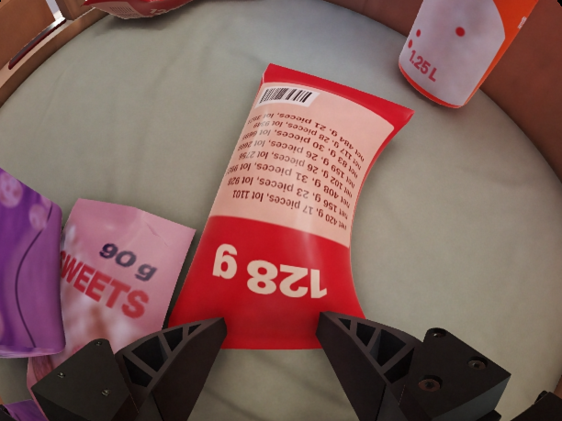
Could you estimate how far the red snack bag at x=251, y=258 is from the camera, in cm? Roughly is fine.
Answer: 10
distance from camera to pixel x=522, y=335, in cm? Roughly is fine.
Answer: 11
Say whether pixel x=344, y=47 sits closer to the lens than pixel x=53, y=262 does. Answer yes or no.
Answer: No
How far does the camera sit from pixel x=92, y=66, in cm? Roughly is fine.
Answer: 21
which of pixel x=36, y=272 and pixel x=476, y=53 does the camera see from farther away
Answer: pixel x=476, y=53
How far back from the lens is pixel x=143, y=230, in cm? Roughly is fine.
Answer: 12
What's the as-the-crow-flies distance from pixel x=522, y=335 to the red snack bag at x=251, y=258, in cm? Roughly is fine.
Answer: 23
